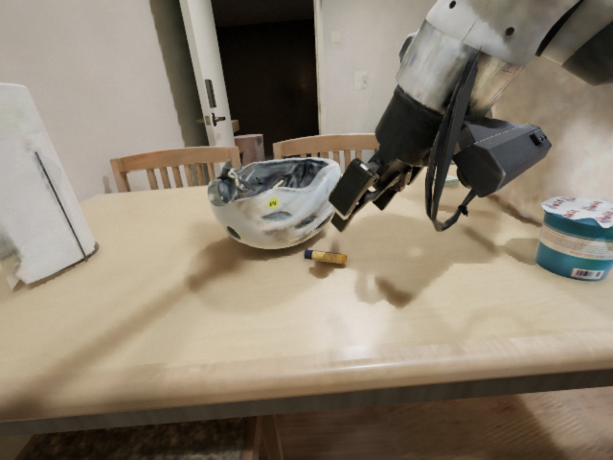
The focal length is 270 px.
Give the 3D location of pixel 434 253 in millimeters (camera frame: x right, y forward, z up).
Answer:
(202, 432, -38)

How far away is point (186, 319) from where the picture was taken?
32.7cm

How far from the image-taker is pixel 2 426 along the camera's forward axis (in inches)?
11.95

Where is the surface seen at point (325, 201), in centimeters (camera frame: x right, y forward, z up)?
(2.9, 42.5, 4.4)

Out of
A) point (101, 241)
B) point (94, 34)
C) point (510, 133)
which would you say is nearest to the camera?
point (510, 133)

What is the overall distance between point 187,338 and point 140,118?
1.349 metres

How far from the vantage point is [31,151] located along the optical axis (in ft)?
1.299

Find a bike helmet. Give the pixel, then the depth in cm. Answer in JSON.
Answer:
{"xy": [305, 203], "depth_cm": 39.5}

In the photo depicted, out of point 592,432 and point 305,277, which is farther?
point 592,432

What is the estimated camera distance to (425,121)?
0.780ft

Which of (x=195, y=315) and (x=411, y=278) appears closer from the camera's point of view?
(x=195, y=315)

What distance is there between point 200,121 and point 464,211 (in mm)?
1796

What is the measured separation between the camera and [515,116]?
46.2cm

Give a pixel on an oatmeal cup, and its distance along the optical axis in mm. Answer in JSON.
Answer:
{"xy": [576, 238], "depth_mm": 336}

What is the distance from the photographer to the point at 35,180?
403 mm

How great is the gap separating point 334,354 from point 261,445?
860 mm

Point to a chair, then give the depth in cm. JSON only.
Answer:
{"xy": [121, 169], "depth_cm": 98.2}

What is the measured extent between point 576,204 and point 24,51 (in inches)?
49.91

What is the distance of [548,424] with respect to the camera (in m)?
0.899

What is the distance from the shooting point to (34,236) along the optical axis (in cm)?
40.9
